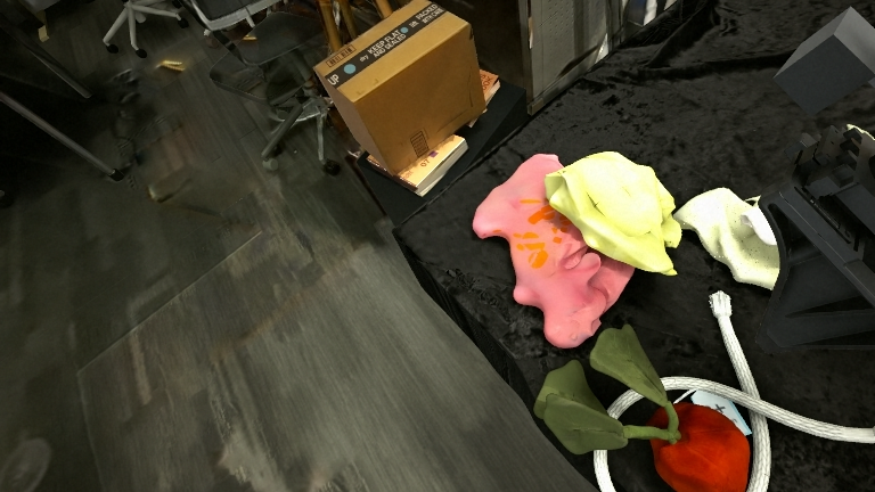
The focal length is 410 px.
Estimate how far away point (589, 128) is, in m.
0.616
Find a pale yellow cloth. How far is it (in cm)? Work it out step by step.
Location: (640, 208)
Endpoints: (547, 175), (681, 234)
Span in pixels = sqrt((681 - 547)^2 + (234 - 175)^2) = 146 px
Real span ≈ 16.7 cm
Depth = focal length * real span / span in pixels = 410 * 16.7 / 146 = 46.9 cm
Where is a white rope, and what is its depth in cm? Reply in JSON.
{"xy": [863, 436], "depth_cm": 32.6}
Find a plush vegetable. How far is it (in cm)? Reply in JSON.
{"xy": [714, 447], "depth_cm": 32.8}
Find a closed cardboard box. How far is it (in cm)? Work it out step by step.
Location: (415, 81)
Endpoints: (347, 125), (473, 40)
Span in pixels = sqrt((473 - 347)^2 + (125 - 40)^2) = 152 px
Real span ≈ 37.8 cm
Depth = focal length * real span / span in pixels = 410 * 37.8 / 152 = 102.0 cm
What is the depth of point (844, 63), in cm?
17.8
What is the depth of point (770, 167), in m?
0.517
